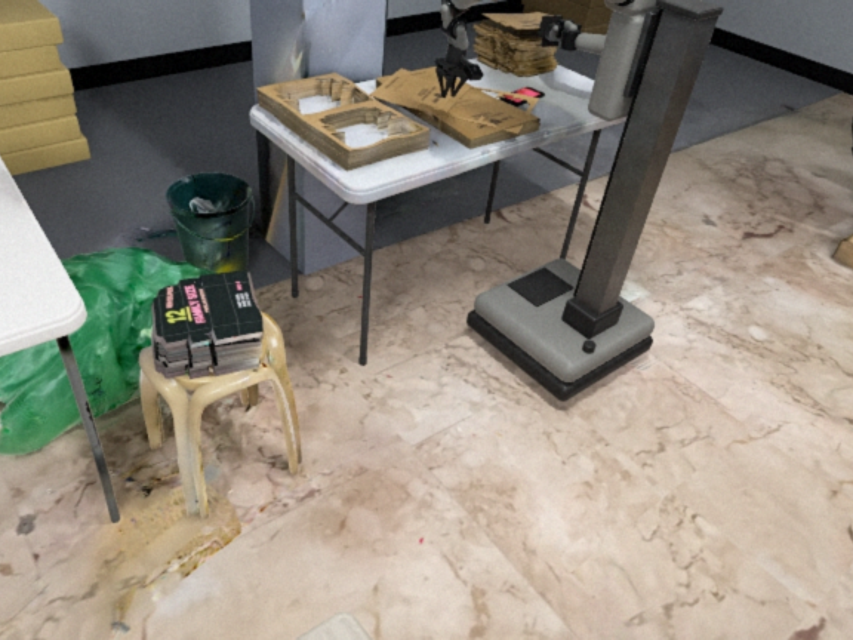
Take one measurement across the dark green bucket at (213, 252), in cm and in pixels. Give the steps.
Real span ≈ 28.0 cm
Opposite edges: (175, 222), (251, 222)
Apparent span = 251 - 175 = 76 px
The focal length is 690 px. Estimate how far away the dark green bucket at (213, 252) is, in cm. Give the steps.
Depth = focal length × real span / apparent span = 690 × 28.0 / 76 = 254.2 cm
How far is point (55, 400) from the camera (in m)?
2.018
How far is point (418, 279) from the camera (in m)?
2.790
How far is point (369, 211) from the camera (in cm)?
198.5
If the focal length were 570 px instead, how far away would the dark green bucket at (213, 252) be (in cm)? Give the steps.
Depth = focal length × real span / apparent span = 570 × 28.0 / 76 = 210.0 cm
